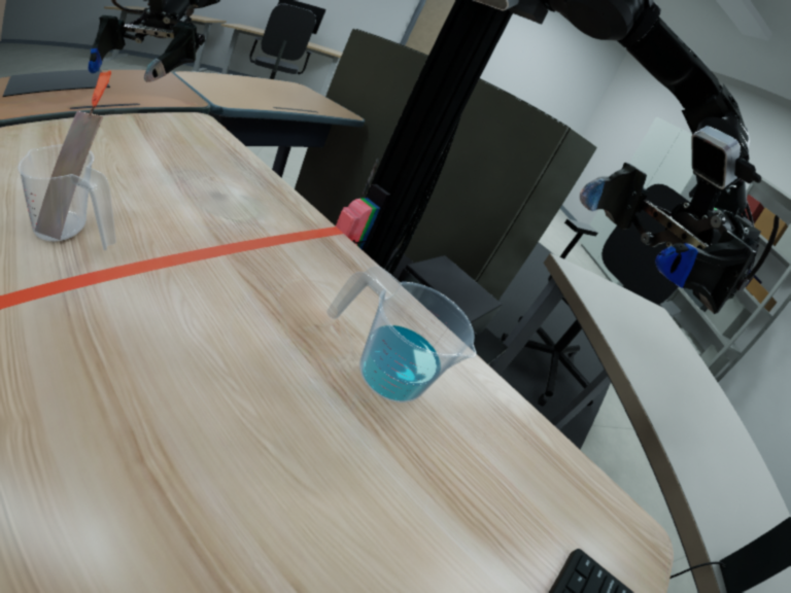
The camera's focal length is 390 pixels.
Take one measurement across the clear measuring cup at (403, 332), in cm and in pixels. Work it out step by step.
True span ≈ 12.2 cm
Endpoints: (360, 271), (437, 379)
Apparent span = √((437 − 360)² + (379 − 271)²) = 133 px
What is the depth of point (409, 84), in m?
1.114
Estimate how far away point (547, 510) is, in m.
0.326
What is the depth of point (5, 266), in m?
0.260
